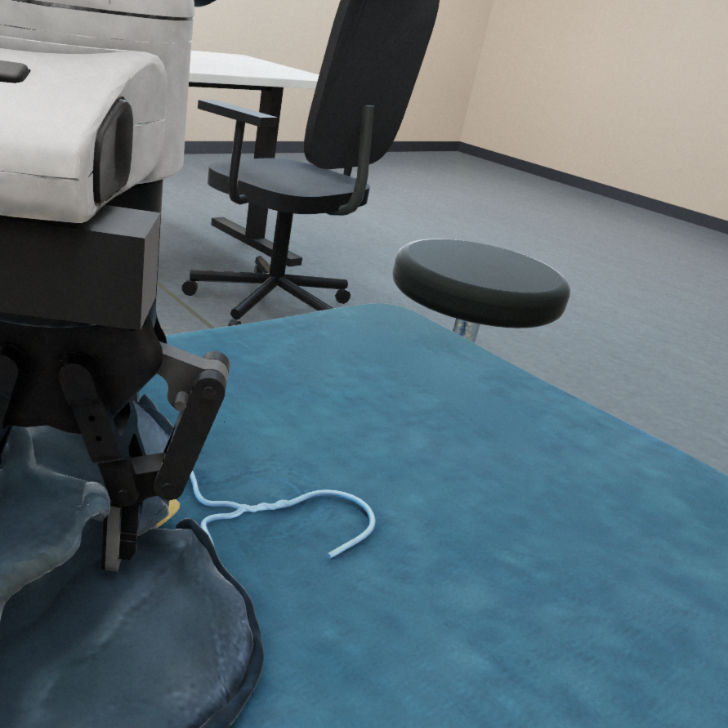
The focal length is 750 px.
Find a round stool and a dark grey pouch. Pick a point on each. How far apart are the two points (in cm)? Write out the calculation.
Round stool: at (534, 287), depth ~ 132.9 cm
Dark grey pouch: at (109, 696), depth ~ 28.3 cm
Difference in the image plane ~ 61.0 cm
Depth difference = 132.9 - 28.3 = 104.6 cm
Straight-line distance = sqrt(difference in the image plane**2 + depth difference**2) = sqrt(61.0**2 + 104.6**2) = 121.1 cm
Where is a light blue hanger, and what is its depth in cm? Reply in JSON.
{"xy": [356, 499], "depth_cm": 46.0}
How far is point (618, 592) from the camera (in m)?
0.426
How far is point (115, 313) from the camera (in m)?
0.197
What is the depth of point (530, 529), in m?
0.468
